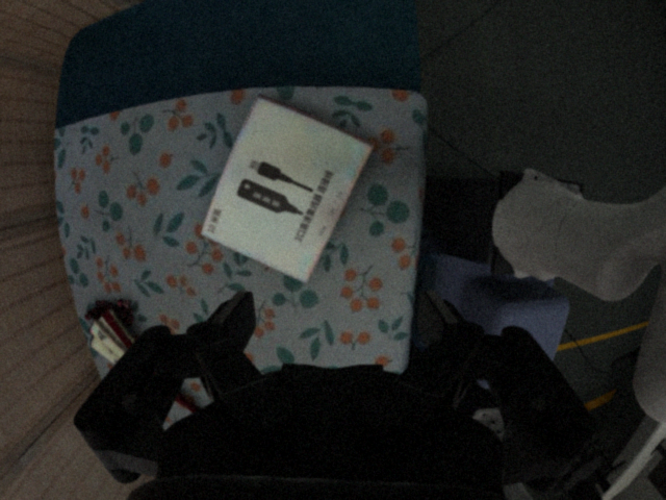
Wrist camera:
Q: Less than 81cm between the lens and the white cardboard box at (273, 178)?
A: Yes
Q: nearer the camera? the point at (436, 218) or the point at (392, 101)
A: The point at (392, 101)
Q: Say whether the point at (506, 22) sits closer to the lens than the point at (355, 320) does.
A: No
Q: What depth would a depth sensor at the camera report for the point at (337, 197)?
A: 36.0cm
